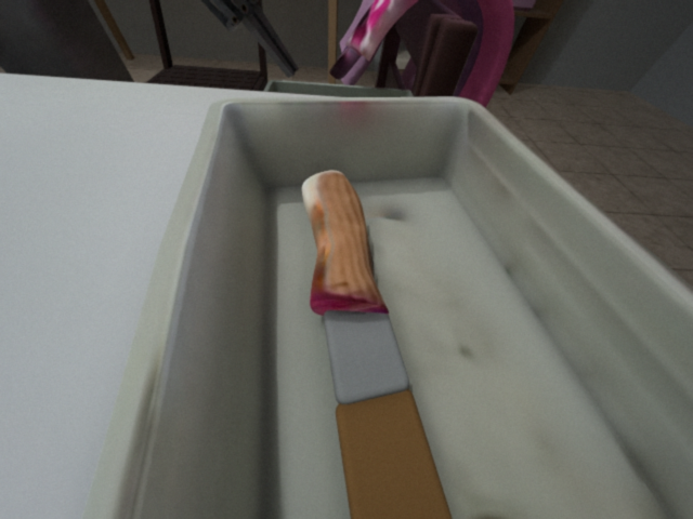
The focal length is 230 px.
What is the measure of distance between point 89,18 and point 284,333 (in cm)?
76.5

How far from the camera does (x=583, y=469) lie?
7.0cm

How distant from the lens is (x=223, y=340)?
64 millimetres

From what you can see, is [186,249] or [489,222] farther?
[489,222]

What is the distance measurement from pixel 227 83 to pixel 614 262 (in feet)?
4.090

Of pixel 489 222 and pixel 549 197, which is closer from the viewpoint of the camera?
pixel 549 197

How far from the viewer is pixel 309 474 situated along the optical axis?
6.6cm

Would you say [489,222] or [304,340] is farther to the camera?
[489,222]

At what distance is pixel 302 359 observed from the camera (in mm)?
83

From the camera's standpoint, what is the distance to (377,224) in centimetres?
12.5

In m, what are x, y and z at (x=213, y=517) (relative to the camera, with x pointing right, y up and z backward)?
(-0.027, -0.052, -0.047)

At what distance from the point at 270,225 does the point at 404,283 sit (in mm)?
73

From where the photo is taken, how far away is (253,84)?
944 mm

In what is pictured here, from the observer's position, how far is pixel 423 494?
0.060m

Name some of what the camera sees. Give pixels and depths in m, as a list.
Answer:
- brown-handled brush (373, 385): 0.072 m

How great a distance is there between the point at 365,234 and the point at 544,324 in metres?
0.083

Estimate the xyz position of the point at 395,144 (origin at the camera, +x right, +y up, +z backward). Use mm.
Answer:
(28, 65, -131)

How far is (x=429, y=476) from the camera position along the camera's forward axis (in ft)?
0.203
